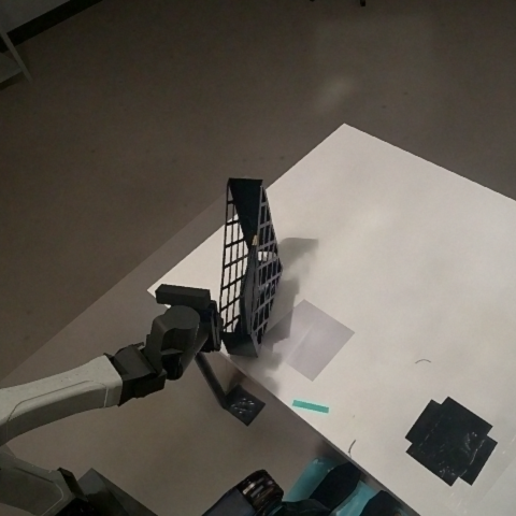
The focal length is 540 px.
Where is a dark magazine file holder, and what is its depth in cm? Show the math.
Pixel: (251, 202)
Opposite edges: (246, 356), (257, 179)
Span in the image = √((257 − 246)² + (356 − 179)²) = 177 px
True span ≈ 38.0 cm
Depth = focal length × true span ÷ span in the image = 540 × 38.0 ÷ 177 = 115.9 cm
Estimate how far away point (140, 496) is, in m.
1.762
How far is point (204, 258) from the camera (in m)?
1.365
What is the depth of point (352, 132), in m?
1.603
